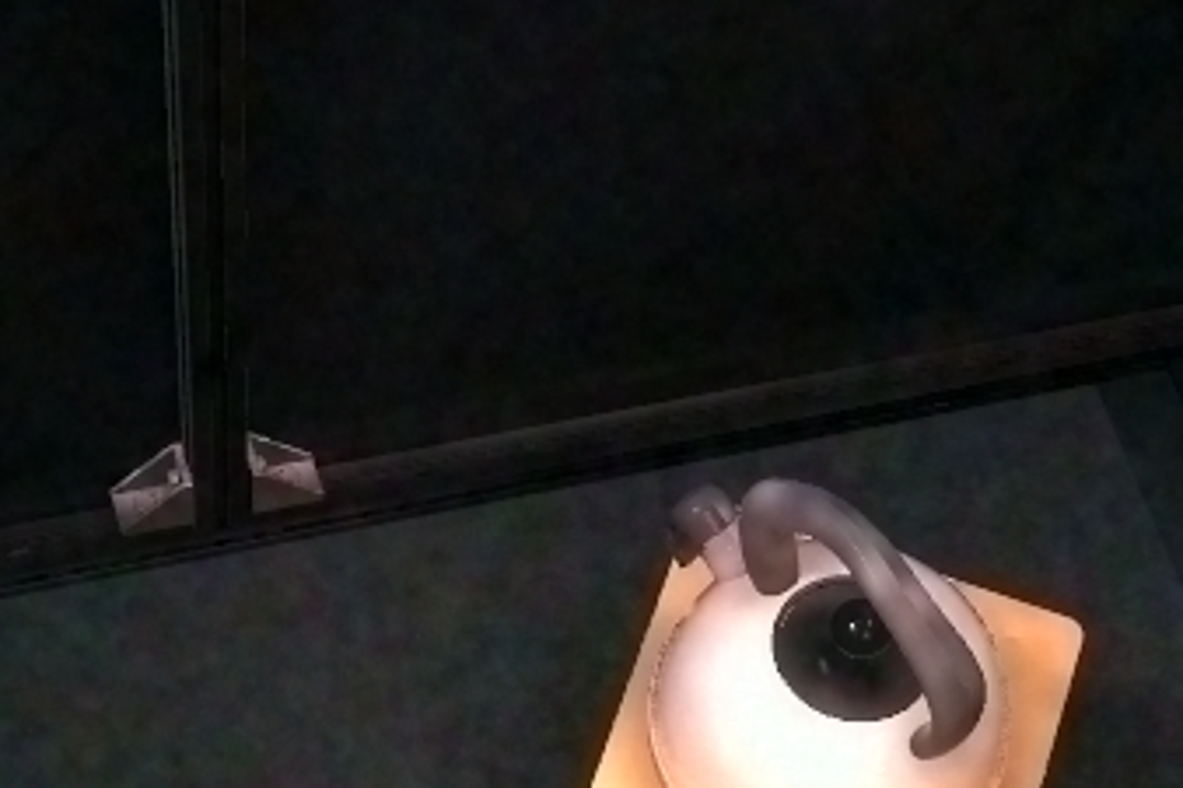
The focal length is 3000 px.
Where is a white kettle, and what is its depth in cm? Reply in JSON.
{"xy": [946, 747], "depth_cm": 98.5}
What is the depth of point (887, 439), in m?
1.258
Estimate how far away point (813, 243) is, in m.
1.163
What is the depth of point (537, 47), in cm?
99.7
